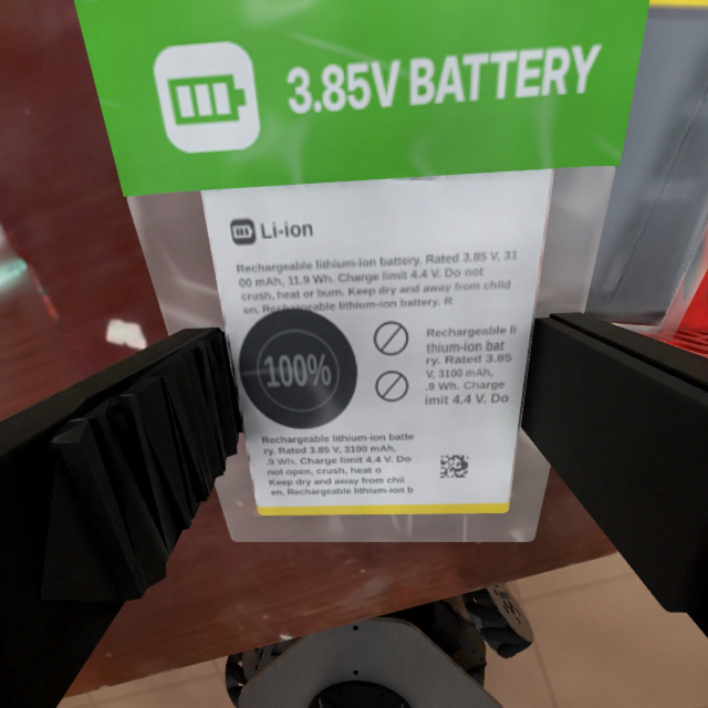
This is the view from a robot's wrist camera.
In camera coordinates, pixel 616,344 has a depth of 2.1 inches.
In camera coordinates, pixel 621,331 has a depth of 2.3 inches.
In camera coordinates, pixel 391,147 has a depth of 2.4 inches.
In camera coordinates, pixel 610,270 has a depth of 4.5 inches.
